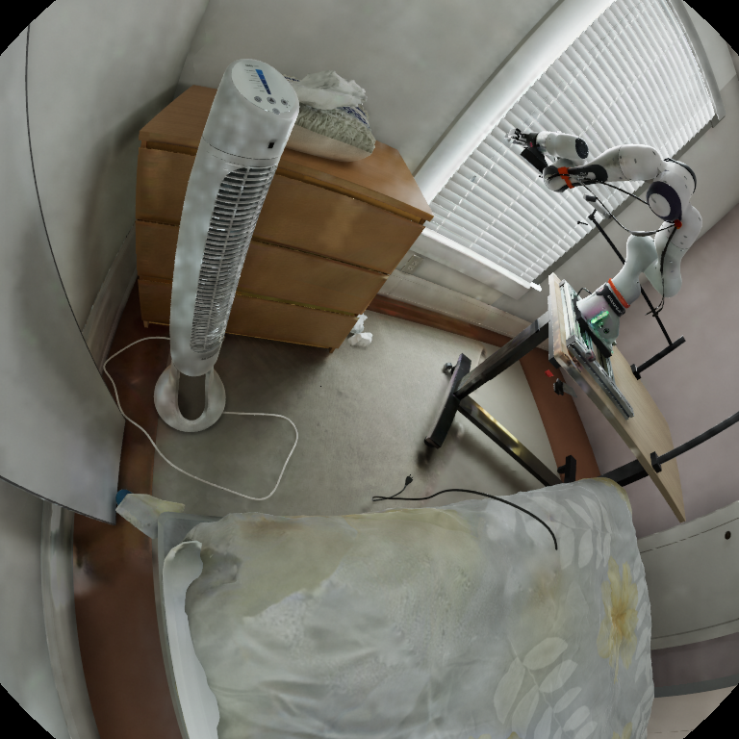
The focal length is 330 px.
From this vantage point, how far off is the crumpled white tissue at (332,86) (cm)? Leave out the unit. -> 58.0
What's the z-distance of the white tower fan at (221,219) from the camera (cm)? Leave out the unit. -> 45.6
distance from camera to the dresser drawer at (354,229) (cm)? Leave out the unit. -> 87.5
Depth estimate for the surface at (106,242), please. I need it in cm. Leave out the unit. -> 71.5
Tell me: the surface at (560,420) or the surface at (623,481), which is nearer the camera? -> surface at (623,481)
